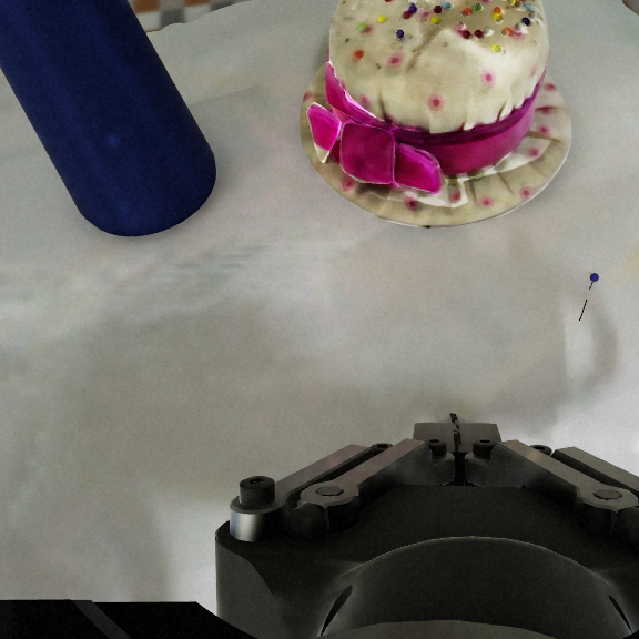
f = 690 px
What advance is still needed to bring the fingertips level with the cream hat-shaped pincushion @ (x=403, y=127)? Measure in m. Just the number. 0.038
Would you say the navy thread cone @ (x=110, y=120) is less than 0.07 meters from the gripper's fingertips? No.
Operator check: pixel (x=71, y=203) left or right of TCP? left
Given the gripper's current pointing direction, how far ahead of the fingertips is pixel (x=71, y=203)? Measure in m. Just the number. 0.062
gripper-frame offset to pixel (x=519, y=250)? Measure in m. 0.027 right / 0.058 up / 0.042 forward
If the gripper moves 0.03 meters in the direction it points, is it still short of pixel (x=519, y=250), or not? Yes.
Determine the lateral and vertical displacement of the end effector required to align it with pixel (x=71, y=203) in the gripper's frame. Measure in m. 0.163 left / 0.076 up
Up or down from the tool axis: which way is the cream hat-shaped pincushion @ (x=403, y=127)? up
